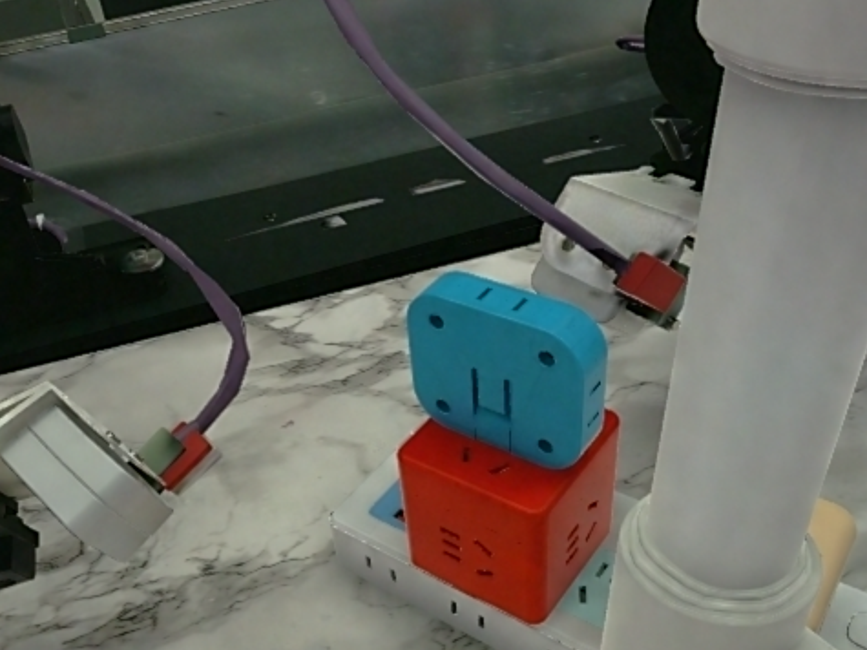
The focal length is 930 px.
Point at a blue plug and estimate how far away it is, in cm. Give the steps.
Pixel: (504, 356)
Edges: (408, 340), (603, 399)
Span in pixels = √((603 − 408)² + (399 − 340)²) = 204 px
Actual span ≈ 6.7 cm
Distance from the camera = focal length × actual span / span in pixels = 930 × 6.7 / 204 = 30.5 cm
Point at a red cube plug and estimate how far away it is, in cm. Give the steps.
Pixel: (451, 513)
Edges: (405, 524), (612, 513)
Span in pixels = √((612 − 405)² + (524 − 513)²) = 207 px
Actual span ≈ 7.9 cm
Distance from the camera = focal length × actual span / span in pixels = 930 × 7.9 / 207 = 35.5 cm
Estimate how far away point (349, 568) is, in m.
0.40
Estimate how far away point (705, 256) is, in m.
0.12
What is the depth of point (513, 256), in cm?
57.7
